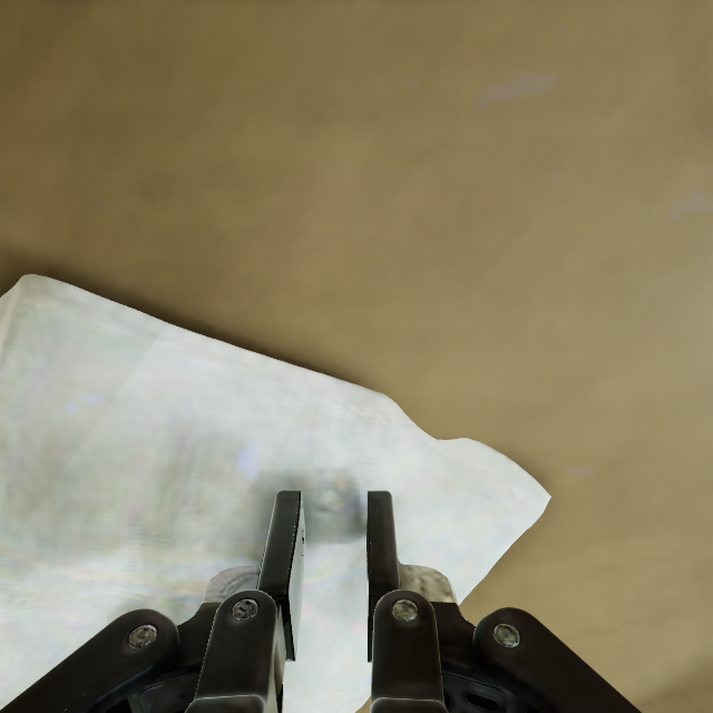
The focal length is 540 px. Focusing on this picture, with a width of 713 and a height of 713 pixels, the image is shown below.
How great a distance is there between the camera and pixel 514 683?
9.2cm

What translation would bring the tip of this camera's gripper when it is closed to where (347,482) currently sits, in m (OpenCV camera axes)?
(0.003, -0.009, 0.002)

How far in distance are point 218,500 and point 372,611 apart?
0.05 meters

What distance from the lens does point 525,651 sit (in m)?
0.10

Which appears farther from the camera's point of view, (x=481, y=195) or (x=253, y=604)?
(x=481, y=195)

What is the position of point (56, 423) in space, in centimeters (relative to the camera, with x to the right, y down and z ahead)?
(-7.0, 1.6, 12.6)

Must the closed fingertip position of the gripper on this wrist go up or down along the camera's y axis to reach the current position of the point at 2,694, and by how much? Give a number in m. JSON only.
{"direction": "down", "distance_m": 0.052}

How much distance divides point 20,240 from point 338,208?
0.09 m

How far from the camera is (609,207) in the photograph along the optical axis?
0.14 metres

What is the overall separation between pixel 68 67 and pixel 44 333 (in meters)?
0.07

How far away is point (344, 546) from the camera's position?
15.6 centimetres

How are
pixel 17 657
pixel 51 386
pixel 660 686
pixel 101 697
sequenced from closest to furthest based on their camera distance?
pixel 101 697
pixel 51 386
pixel 17 657
pixel 660 686

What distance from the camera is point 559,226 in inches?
5.46

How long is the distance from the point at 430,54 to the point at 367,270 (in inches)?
2.09

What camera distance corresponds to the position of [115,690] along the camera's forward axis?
0.296ft

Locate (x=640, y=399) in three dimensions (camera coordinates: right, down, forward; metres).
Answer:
(0.083, 0.013, 0.158)

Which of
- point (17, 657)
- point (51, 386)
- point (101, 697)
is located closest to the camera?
point (101, 697)

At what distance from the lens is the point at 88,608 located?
0.513 ft

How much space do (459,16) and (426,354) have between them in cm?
8.3

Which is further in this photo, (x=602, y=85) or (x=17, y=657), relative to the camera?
(x=17, y=657)

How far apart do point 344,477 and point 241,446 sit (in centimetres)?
3.1

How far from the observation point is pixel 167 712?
3.90 inches

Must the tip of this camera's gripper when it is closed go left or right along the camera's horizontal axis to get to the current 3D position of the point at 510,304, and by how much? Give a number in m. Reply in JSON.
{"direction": "right", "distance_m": 0.048}

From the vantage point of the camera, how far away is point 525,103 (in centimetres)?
12.9

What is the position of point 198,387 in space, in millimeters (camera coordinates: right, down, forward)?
(-39, 8, 132)

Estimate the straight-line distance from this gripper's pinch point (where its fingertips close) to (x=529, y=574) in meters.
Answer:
0.08

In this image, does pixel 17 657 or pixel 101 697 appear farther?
pixel 17 657
